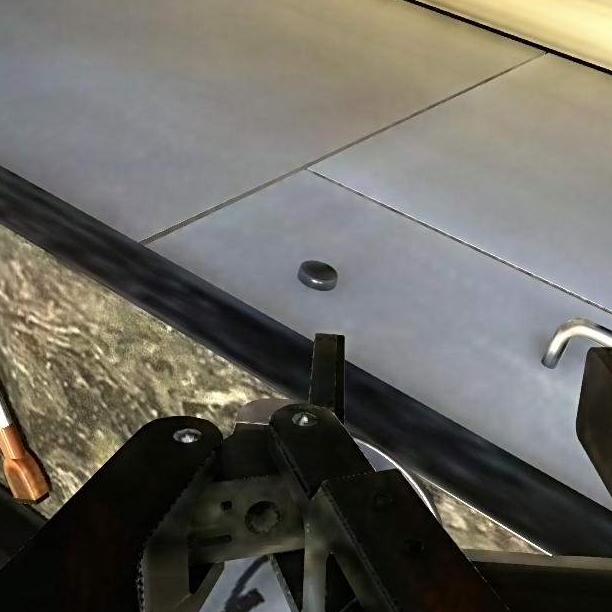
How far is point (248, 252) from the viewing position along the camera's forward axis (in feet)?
1.276

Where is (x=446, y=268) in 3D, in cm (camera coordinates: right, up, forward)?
(8.0, 2.1, 42.2)

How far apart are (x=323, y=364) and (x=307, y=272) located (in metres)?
0.231

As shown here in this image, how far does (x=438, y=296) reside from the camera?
1.296 feet

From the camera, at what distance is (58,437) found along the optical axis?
38.5cm

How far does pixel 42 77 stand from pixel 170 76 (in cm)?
10.1

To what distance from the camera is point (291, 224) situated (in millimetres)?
425

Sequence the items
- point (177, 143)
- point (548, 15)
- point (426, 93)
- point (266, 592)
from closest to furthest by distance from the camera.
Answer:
1. point (266, 592)
2. point (177, 143)
3. point (426, 93)
4. point (548, 15)

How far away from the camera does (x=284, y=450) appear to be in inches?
4.38

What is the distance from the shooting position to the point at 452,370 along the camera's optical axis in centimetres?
34.3

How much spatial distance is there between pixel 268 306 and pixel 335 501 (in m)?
0.263

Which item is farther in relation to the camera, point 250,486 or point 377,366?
point 377,366

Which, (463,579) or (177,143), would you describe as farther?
(177,143)

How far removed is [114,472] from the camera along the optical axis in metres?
0.104

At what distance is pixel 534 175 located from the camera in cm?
57.7

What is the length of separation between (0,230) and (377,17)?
2.250 feet

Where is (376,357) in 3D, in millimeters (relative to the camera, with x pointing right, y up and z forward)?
(32, -24, 339)

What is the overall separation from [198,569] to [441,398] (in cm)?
22.3

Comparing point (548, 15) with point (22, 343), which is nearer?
point (22, 343)

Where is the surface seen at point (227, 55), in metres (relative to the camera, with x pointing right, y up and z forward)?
(-0.069, 0.222, 0.654)

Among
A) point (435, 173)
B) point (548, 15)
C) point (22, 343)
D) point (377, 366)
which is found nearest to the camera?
point (377, 366)

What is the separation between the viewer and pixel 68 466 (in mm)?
391

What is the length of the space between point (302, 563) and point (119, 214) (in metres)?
0.303
